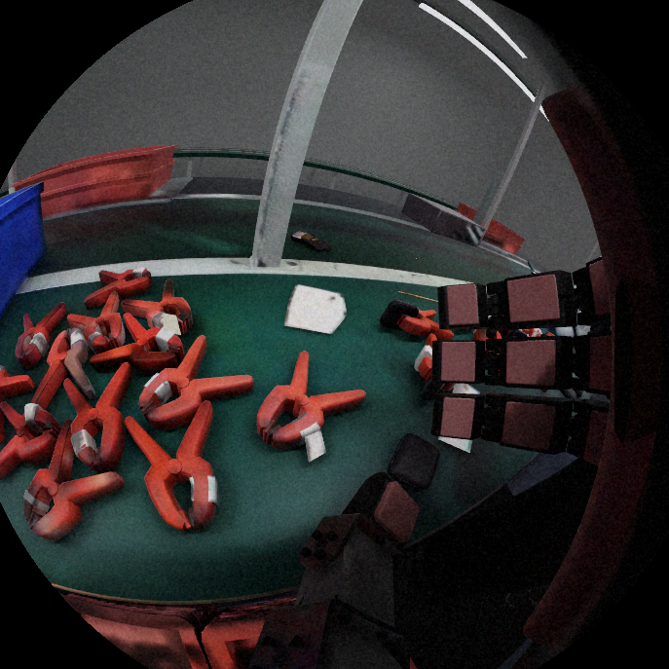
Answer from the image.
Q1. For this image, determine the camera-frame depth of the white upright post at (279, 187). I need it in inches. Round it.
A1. roughly 10in

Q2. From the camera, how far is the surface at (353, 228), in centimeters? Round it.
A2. roughly 56cm

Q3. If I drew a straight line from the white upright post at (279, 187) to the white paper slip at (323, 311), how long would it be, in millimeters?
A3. roughly 150mm

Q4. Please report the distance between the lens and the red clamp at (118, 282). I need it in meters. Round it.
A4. roughly 0.21m

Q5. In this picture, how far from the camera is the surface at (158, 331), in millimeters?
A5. roughly 177mm

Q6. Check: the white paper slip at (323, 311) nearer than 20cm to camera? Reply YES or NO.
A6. NO

